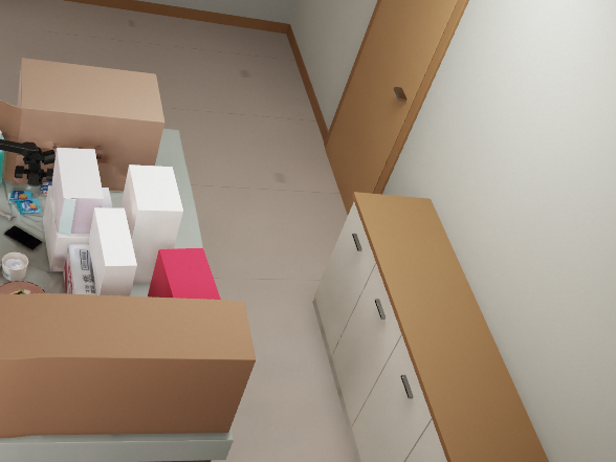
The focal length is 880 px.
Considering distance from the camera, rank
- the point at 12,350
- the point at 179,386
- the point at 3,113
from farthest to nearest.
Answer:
1. the point at 3,113
2. the point at 179,386
3. the point at 12,350

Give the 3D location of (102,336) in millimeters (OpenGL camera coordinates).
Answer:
(-746, -383, -3181)

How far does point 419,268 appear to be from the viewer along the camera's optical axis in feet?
13.87

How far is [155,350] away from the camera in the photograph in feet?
10.51

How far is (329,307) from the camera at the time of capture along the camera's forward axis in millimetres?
4763

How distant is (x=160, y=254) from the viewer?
3745mm

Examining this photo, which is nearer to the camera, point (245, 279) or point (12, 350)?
point (12, 350)

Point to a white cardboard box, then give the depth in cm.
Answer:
[77, 184], 379.5 cm

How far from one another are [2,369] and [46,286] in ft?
2.98

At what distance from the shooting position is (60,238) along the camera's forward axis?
384.5 centimetres

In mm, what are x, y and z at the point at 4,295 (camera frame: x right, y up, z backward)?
(-1103, -236, -3193)

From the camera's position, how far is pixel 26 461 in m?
3.41

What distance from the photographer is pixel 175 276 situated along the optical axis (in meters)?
3.67

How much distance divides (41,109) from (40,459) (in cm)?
160.0

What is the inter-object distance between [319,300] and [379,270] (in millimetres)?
827

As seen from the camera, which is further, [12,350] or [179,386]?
[179,386]

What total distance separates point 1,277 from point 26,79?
98.8 cm

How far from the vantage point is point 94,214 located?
147.96 inches

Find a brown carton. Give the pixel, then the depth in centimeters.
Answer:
(145, 368), 320.3 centimeters

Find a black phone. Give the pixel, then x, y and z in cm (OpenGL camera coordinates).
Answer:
(26,238), at (-130.3, -3.4, -406.7)
